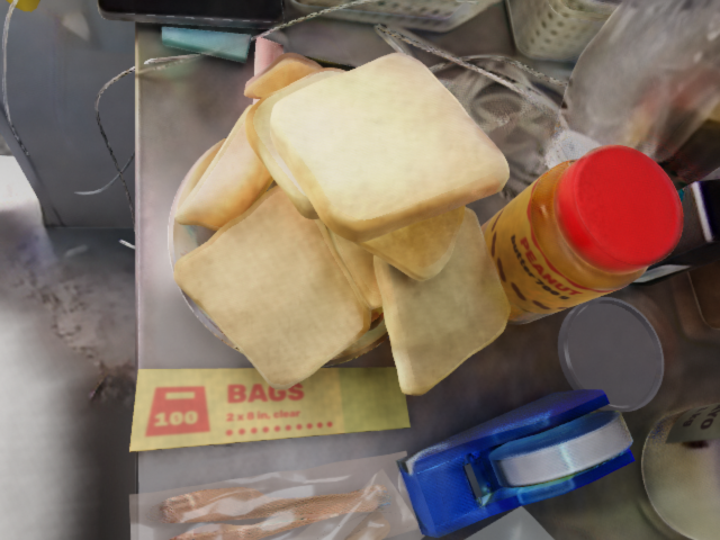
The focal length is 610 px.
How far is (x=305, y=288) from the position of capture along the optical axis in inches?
14.42

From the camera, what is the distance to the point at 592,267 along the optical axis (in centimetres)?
37.6

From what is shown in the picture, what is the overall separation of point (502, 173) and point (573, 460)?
19.1 cm

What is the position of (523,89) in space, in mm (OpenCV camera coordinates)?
(155, -171, 576)

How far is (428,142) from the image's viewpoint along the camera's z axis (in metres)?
0.285

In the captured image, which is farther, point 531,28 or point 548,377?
point 531,28

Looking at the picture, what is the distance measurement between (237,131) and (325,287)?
107 mm

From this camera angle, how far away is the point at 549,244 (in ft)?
1.244

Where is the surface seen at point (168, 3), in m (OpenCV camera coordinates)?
(-0.155, -0.214, 0.491)

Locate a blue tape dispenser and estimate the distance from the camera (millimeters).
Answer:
[462, 468], 411 millimeters

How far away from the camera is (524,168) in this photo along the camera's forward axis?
0.549 metres

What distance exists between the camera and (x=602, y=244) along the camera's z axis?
1.158 feet

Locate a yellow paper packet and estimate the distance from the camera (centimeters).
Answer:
(351,395), 44.4 centimeters

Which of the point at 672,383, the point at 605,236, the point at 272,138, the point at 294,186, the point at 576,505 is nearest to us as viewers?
the point at 272,138

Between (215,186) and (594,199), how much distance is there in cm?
22.6

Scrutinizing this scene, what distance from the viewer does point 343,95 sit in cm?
29.2

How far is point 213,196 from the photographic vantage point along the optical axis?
0.366 meters

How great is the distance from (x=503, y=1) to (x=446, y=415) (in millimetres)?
408

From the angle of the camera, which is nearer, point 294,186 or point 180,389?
point 294,186
